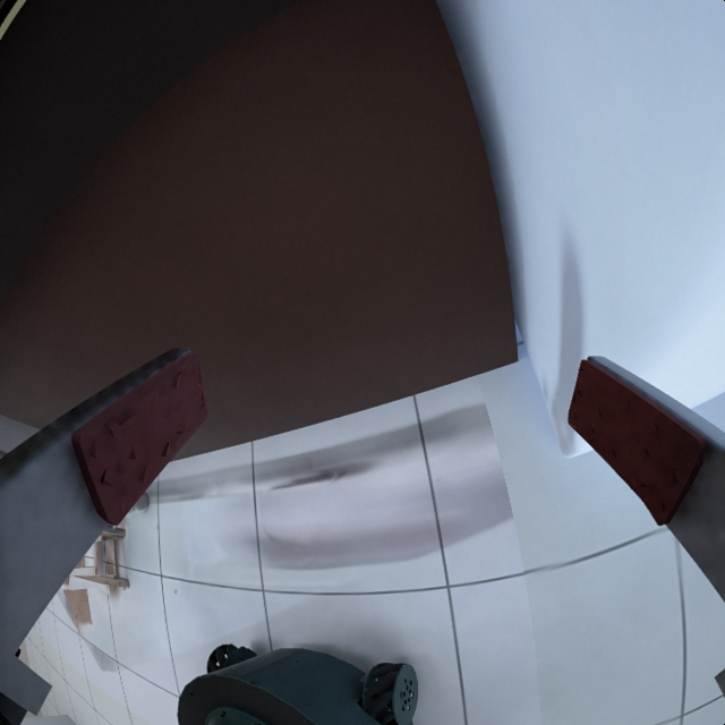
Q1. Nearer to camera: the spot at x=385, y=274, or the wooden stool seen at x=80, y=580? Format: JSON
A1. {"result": "spot at x=385, y=274"}

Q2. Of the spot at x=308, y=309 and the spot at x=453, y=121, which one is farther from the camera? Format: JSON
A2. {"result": "spot at x=308, y=309"}

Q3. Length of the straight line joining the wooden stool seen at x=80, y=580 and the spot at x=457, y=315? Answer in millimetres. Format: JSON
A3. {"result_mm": 1432}

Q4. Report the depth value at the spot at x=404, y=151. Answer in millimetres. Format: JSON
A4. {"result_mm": 265}

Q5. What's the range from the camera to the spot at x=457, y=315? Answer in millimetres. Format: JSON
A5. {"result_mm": 512}

